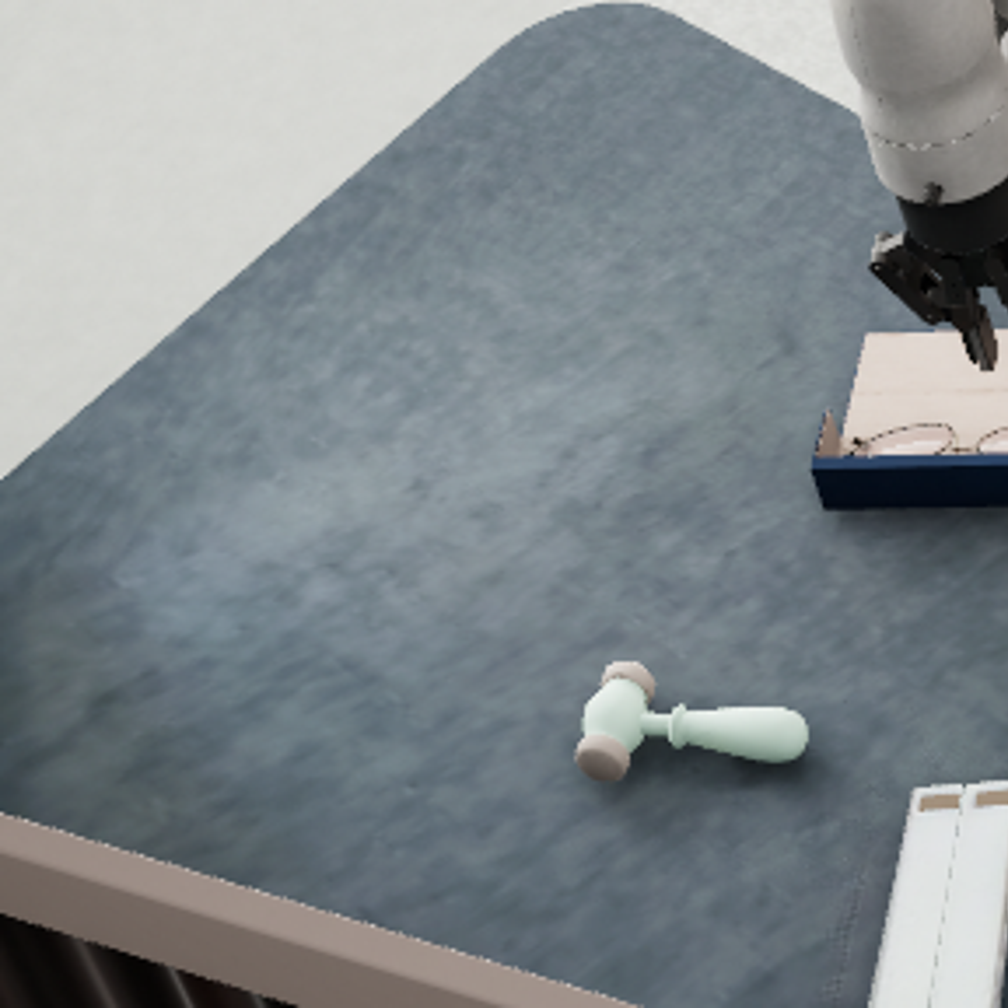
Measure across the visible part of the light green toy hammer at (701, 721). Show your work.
Physical size ≈ 12.8 cm
Endpoints: (585, 721), (804, 721)
Apparent size = 804 - 585 = 219 px
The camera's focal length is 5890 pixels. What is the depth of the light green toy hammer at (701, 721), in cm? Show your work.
Distance from the camera = focal length × physical size / apparent size = 5890 × 12.8 / 219 = 344.3 cm
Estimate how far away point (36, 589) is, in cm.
360.5
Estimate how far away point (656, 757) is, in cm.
339.9
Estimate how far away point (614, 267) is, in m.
3.687
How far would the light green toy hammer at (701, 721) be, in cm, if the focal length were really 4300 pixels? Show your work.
Distance from the camera = focal length × physical size / apparent size = 4300 × 12.8 / 219 = 251.3 cm
